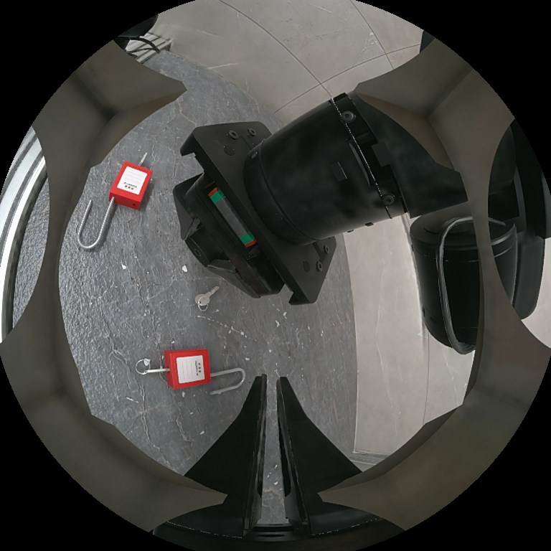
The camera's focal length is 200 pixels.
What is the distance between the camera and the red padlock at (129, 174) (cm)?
The red padlock at (129, 174) appears at a camera distance of 15.2 centimetres.
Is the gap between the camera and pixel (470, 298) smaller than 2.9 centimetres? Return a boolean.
false
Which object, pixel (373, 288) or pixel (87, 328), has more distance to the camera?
Given pixel (373, 288) and pixel (87, 328), the farther one from the lens is pixel (373, 288).
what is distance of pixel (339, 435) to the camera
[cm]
Pixel (339, 435) is at a depth of 39.9 centimetres.
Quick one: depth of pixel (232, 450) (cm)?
Pixel (232, 450) has a depth from the camera of 4.0 centimetres.
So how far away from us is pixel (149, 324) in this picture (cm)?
The depth of pixel (149, 324) is 17.0 centimetres.
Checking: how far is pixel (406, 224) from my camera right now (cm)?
In this image, the depth of pixel (406, 224) is roughly 50.6 centimetres.
